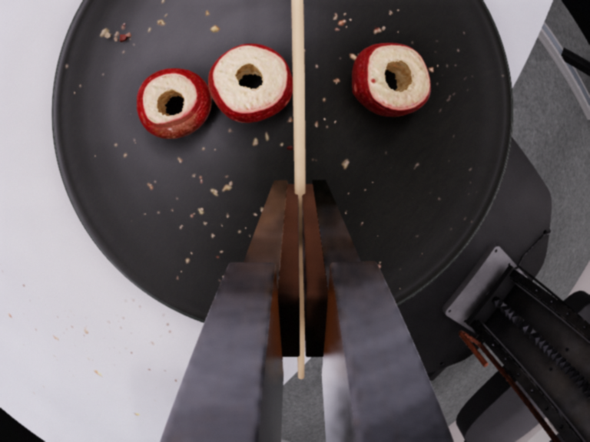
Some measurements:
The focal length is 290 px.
does pixel (x=66, y=23) sit further than 20 cm away from the lens Answer: No
Let me know the depth of pixel (x=308, y=3). Give it in cm. Answer: 9.9
Depth reading at the red cored fruit at (x=263, y=66)? Give it in cm. Answer: 9.2
What is the true 3D distance from pixel (x=26, y=299) to the red cored fruit at (x=263, y=66)? Give it in cm. Answer: 21.9
Estimate, in the real 3D scene, the distance from pixel (x=66, y=23) to pixel (x=422, y=339). Give it in cm. Answer: 67.9
Give me the depth of pixel (x=422, y=339). Give it in cm. Answer: 53.2
Find the real distance, not the image one, between pixel (x=423, y=8) and pixel (x=114, y=202). Give it in cm. Answer: 16.1
